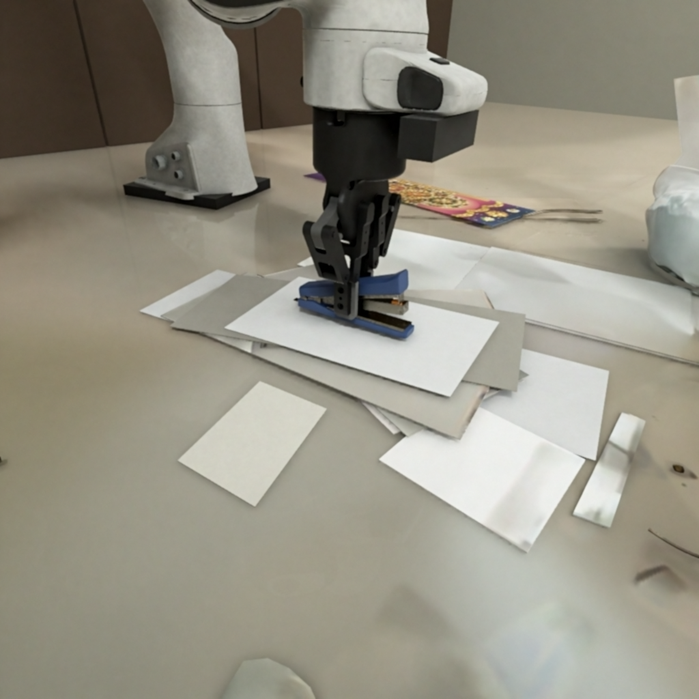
Q: What is the Euclidean distance between the colourful printed card at (452, 202) and the blue stapler at (381, 291) (m)? A rough figure will do. Number only.
A: 0.52
Q: Distance of the narrow white strip at (592, 500) relative to point (95, 427) (m)? A rough figure will do. Number only.
A: 0.35
Q: Compare the depth of the narrow white strip at (592, 500) and the blue stapler at (381, 291). Which is farther?
A: blue stapler
Q: Am I right that point (95, 427) is closer to the camera than point (520, 672), or not? (Y/N)
A: N
Q: For this image, determine the depth of the colourful printed card at (452, 202). I need it in m. A rough figure will do. Number only.
A: 0.88
Q: Along the viewing direction, how far away is point (335, 482) (m)? A rough figure will do. Number only.
A: 0.32
Q: I want the one farther from the camera, point (328, 75) or point (297, 200).
A: point (297, 200)
